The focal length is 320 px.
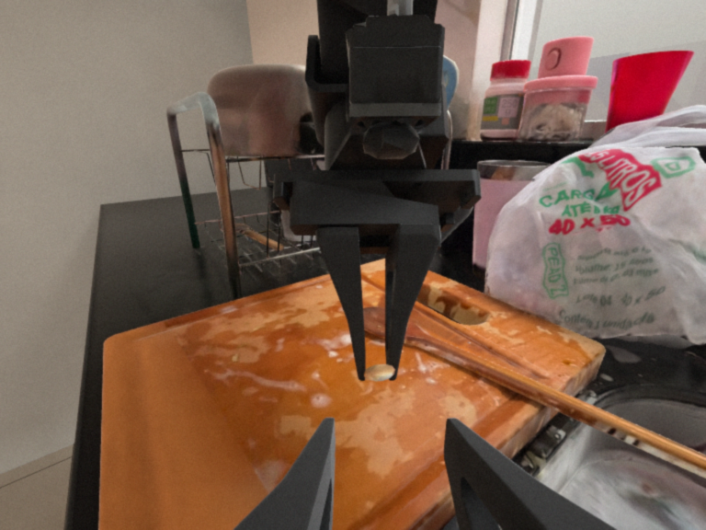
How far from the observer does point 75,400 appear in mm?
1204

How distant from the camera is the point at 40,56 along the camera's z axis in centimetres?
88.7

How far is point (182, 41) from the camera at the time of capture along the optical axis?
3.464 ft

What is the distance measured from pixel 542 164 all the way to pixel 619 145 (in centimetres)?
10.6

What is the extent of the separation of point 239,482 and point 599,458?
35.9 centimetres

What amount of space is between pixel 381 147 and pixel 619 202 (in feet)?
1.047

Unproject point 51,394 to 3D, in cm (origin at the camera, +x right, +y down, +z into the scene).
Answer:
(-109.6, 46.9, 115.1)

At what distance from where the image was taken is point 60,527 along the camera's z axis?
98.0 cm

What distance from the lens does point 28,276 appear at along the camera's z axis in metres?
1.015

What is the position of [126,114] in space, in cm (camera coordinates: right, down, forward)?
(-73.6, -48.8, 103.1)

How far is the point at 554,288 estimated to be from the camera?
32.6 centimetres

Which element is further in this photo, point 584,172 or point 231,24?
point 231,24

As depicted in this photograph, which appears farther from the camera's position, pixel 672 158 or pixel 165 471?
pixel 672 158

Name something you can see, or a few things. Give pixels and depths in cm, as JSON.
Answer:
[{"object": "wire dish rack", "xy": [216, 147], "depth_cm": 34.9}, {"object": "pink lidded container", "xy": [553, 106], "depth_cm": 42.9}, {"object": "wooden spoon", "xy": [468, 359], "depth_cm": 26.1}, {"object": "red plastic cup", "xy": [643, 92], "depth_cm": 36.6}]

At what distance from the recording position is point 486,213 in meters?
0.452

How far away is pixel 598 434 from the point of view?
0.305 metres

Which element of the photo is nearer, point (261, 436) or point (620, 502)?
point (261, 436)

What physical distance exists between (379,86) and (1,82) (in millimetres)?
1313
